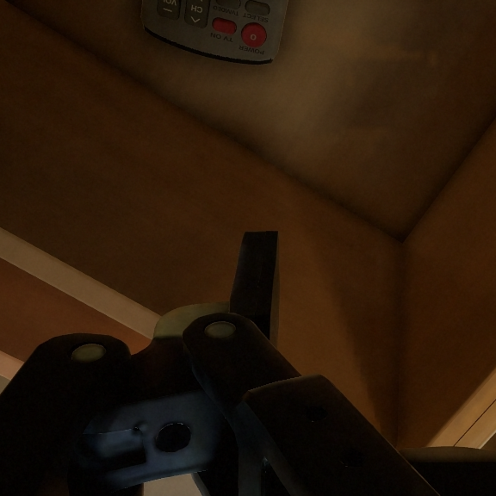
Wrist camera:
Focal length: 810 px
camera range to the surface at (218, 38) (cm): 29.5
the surface at (476, 214) side relative to gripper (left/right): right
the surface at (59, 29) sideways correction (cm; count right as positive): -12.0
Cam-frame gripper up/down to face the surface at (59, 29): up
